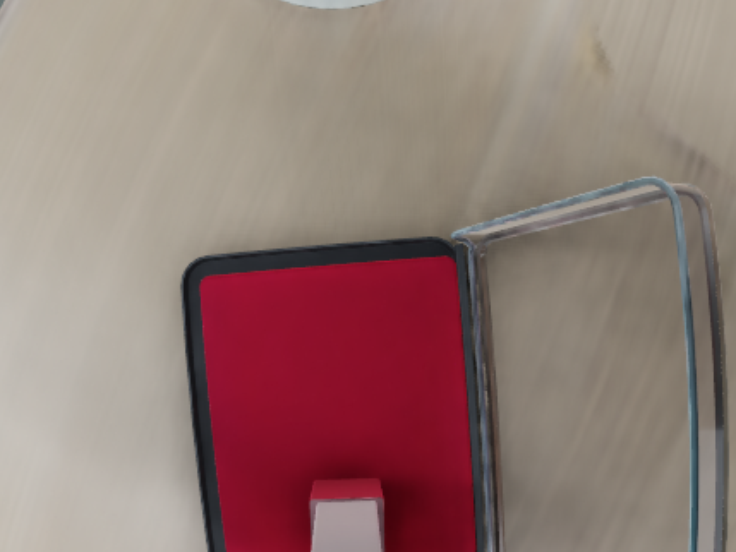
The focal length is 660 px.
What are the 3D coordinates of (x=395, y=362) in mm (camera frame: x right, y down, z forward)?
(8, 24, 179)

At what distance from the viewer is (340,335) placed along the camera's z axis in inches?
7.06

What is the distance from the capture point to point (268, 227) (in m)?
0.19

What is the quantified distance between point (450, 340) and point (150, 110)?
113 mm

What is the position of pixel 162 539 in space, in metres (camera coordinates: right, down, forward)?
(-0.062, 0.079, 0.181)

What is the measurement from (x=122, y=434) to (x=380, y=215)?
10.0 centimetres

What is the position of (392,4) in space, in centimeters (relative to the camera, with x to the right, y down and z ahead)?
(0.8, -8.6, 19.7)

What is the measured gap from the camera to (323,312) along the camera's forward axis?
18.0 centimetres

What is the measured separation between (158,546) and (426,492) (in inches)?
3.25

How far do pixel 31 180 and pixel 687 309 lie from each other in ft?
0.61

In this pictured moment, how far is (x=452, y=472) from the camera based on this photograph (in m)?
0.18

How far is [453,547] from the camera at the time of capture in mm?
175

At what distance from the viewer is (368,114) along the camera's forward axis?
19.3 centimetres

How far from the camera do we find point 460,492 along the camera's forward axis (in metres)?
0.18

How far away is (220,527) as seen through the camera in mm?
178

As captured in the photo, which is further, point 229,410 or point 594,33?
point 594,33

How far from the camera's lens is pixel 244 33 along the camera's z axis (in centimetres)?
19.4

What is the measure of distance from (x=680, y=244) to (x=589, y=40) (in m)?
0.11

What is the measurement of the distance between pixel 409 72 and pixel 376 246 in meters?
0.06
